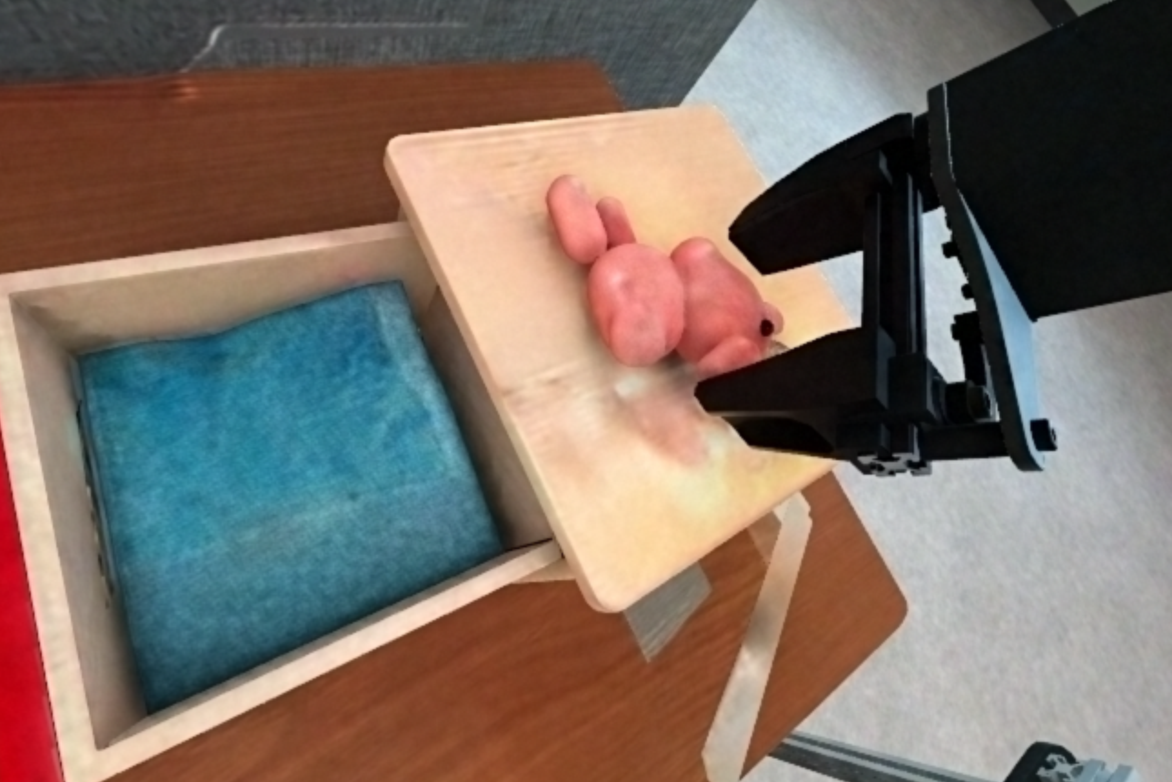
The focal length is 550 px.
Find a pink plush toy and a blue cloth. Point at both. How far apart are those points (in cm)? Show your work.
Pink plush toy: at (695, 306), depth ≈ 16.4 cm
Blue cloth: at (208, 471), depth ≈ 16.2 cm
Gap in the image plane ≈ 15.2 cm
Depth gap = 16.4 − 16.2 = 0.2 cm
Distance = √(gap in the image plane² + depth gap²) = √(15.2² + 0.2²) = 15.2 cm
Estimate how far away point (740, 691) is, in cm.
25.8
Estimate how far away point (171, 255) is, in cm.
15.1
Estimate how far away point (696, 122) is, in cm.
23.3
